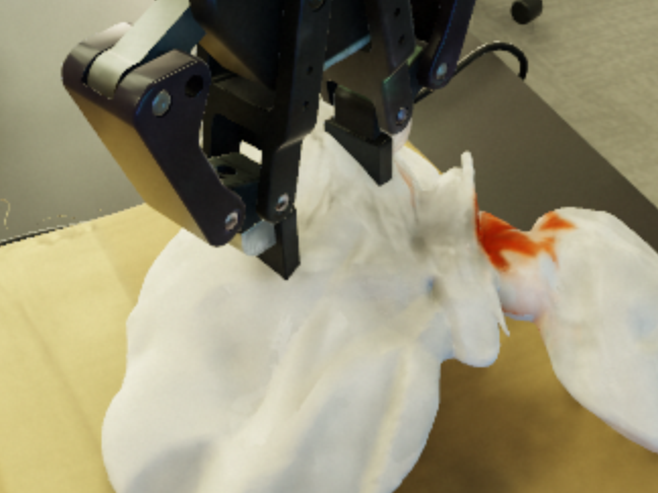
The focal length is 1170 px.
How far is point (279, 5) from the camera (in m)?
0.277
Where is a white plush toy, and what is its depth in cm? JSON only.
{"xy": [238, 396], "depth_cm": 34.0}
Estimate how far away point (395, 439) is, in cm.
32.9
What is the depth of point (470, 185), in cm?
35.7
